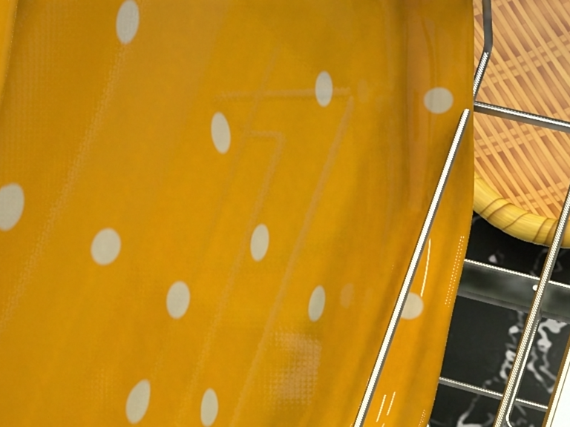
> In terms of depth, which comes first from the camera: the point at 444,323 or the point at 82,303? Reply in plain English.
The point at 82,303.
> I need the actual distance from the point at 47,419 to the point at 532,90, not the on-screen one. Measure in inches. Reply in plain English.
It comes to 20.0 inches.
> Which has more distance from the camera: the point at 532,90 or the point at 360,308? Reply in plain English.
The point at 532,90, I'd say.
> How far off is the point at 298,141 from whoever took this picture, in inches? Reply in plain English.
Around 16.6 inches.
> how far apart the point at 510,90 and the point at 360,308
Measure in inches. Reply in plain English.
Somewhere around 15.3 inches.
